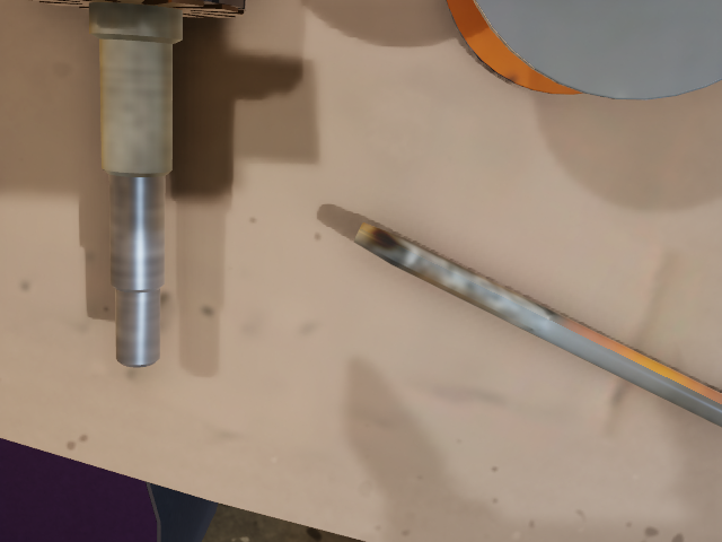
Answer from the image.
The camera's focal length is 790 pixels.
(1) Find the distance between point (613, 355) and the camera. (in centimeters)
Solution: Approximately 17.7 cm.
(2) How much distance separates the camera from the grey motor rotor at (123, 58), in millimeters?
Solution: I'd say 162 mm.
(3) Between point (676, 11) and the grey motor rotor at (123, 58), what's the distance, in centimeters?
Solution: My estimate is 10.5 cm.
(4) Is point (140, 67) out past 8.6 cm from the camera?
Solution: yes
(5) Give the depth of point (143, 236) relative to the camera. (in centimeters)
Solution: Point (143, 236) sits about 17.3 cm away.
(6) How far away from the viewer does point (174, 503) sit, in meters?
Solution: About 0.668 m.
